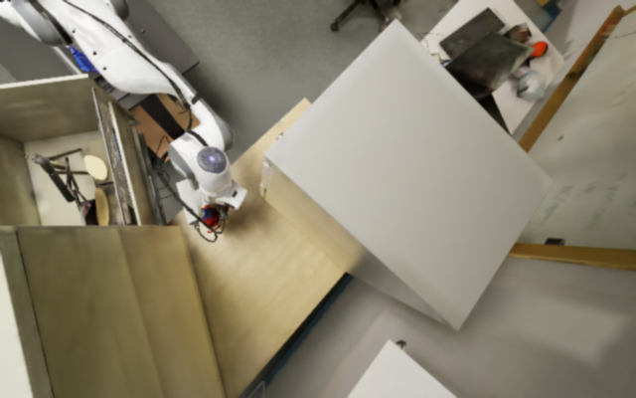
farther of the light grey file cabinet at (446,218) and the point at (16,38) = The point at (16,38)
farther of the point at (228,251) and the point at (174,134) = The point at (174,134)
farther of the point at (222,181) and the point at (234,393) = The point at (234,393)
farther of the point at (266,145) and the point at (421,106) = The point at (266,145)
